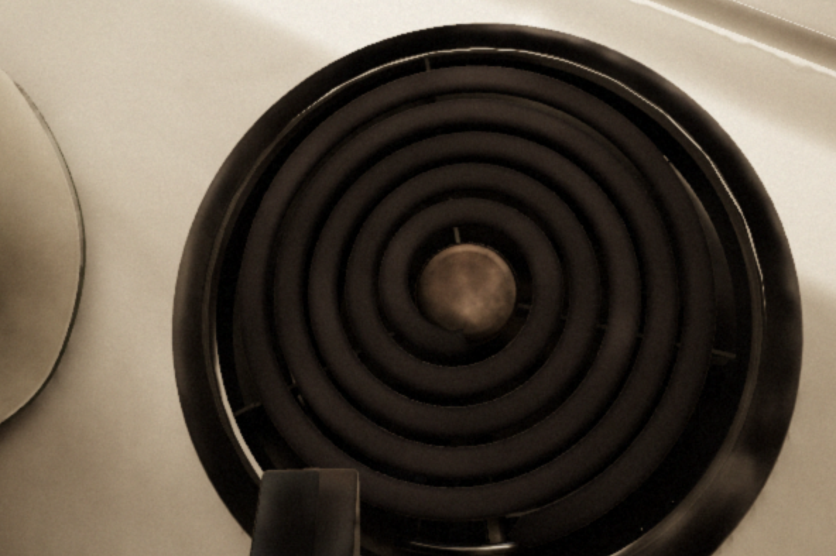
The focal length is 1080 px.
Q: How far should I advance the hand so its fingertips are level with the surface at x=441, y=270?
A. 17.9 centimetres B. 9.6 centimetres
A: A.
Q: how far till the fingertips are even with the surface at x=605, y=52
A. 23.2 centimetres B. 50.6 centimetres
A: A.
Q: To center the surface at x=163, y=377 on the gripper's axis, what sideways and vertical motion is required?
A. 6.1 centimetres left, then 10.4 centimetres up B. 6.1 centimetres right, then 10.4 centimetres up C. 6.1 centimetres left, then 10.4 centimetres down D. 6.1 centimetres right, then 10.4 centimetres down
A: C.
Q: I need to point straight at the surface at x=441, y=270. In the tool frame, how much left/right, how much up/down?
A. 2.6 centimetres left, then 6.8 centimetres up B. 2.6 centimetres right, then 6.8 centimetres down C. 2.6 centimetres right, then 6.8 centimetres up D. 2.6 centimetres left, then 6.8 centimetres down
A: B.
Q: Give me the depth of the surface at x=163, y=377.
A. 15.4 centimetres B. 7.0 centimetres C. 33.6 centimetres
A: C.
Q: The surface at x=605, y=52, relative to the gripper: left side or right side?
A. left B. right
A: B.
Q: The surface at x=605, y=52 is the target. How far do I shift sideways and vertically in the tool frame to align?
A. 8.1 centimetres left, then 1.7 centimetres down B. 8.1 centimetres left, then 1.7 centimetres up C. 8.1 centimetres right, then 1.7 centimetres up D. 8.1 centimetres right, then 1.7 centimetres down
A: D.
